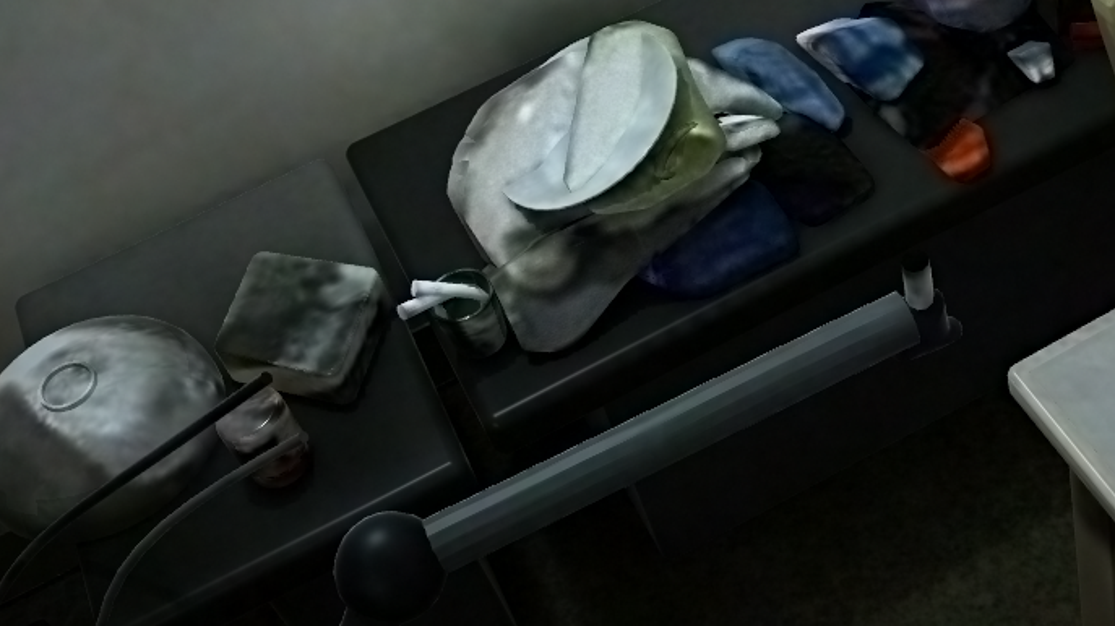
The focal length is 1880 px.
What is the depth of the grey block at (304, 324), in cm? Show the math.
Real size ≈ 13.8 cm
Endpoints: (229, 308), (377, 341)
Size in pixels = √((377 − 229)² + (341 − 308)²) = 152 px
Distance = focal length × real size / size in pixels = 1880 × 13.8 / 152 = 170.7 cm
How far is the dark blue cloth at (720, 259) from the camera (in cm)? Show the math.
Real size ≈ 12.1 cm
Endpoints: (678, 296), (780, 209)
Size in pixels = √((780 − 678)² + (296 − 209)²) = 134 px
Distance = focal length × real size / size in pixels = 1880 × 12.1 / 134 = 169.8 cm
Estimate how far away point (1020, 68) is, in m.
1.803
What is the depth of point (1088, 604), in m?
1.397
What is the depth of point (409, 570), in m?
0.911
